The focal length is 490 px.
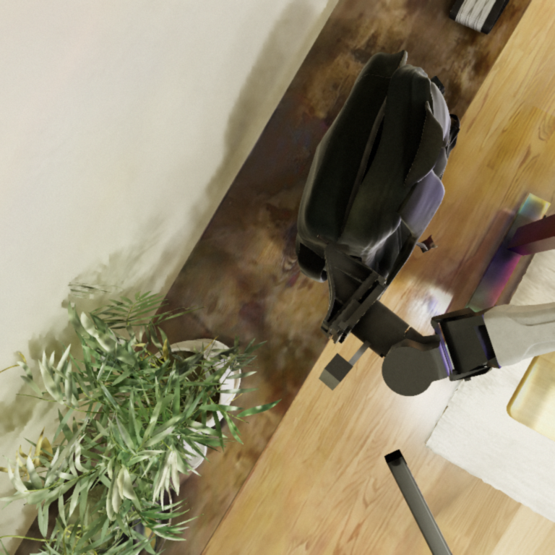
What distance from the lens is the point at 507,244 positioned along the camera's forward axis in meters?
1.652

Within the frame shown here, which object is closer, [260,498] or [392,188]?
[392,188]

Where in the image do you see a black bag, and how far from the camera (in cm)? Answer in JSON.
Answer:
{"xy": [397, 186], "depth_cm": 58.8}

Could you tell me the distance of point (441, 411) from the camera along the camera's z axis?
1741 mm

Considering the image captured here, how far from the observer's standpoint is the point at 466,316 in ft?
2.000

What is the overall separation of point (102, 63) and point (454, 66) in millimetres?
782

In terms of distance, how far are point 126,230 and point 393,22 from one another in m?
0.719

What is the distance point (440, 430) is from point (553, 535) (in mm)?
519

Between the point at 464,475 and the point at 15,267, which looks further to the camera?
the point at 464,475

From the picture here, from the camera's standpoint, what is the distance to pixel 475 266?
1742 millimetres

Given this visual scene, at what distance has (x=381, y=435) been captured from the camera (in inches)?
69.29

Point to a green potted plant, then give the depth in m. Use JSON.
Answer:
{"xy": [175, 401], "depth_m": 0.688}

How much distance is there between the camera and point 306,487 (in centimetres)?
178.2

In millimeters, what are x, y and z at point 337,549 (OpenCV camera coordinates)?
(218, 984, 1766)

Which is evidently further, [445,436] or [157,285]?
[445,436]

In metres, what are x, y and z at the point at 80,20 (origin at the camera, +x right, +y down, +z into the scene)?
(-0.180, -0.234, 0.445)

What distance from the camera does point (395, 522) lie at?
1748 millimetres

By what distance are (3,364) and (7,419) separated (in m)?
0.149

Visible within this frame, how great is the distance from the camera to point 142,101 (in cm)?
61.1
